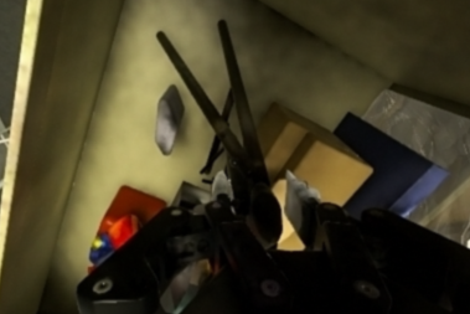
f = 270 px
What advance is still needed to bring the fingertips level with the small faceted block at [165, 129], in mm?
About 110 mm
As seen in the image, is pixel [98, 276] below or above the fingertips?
Below
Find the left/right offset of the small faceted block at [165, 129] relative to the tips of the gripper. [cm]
Left: 7.3 cm
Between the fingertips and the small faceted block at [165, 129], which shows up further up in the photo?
The small faceted block at [165, 129]
